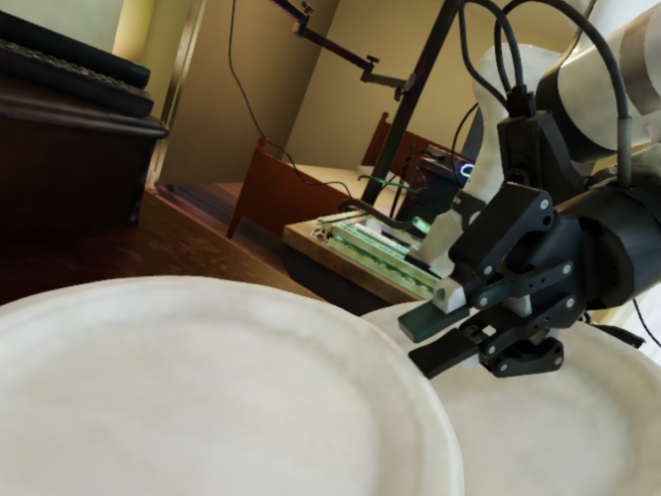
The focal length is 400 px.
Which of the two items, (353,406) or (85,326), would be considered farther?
(85,326)

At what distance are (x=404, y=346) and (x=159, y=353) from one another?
0.209 m

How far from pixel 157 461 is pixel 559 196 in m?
0.311

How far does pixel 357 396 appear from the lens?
0.753ft

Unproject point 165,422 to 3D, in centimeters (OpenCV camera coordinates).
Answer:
(-7.7, 8.2, 19.0)

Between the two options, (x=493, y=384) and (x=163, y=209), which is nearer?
(x=493, y=384)

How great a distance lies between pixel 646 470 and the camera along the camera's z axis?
210mm

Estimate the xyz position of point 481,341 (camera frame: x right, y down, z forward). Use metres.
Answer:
(0.091, 0.056, 0.243)

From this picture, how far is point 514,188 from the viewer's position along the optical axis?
0.229 metres

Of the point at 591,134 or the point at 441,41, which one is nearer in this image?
the point at 591,134

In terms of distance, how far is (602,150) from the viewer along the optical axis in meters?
0.350

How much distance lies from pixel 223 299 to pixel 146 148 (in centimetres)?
21.0

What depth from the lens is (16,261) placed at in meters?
0.314

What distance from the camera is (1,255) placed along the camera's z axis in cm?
31.3

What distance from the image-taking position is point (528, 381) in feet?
0.987

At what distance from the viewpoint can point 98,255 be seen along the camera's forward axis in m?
0.366

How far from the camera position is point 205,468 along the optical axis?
0.563 ft

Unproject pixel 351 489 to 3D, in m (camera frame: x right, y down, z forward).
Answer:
(0.009, 0.103, 0.173)

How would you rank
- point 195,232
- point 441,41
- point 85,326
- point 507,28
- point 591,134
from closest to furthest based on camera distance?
point 85,326 → point 507,28 → point 591,134 → point 195,232 → point 441,41

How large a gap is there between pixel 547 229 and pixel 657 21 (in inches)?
7.03

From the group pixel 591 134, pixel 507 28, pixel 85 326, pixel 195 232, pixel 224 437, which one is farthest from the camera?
pixel 195 232

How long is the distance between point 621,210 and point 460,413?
165mm

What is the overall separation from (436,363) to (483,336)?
0.116 ft
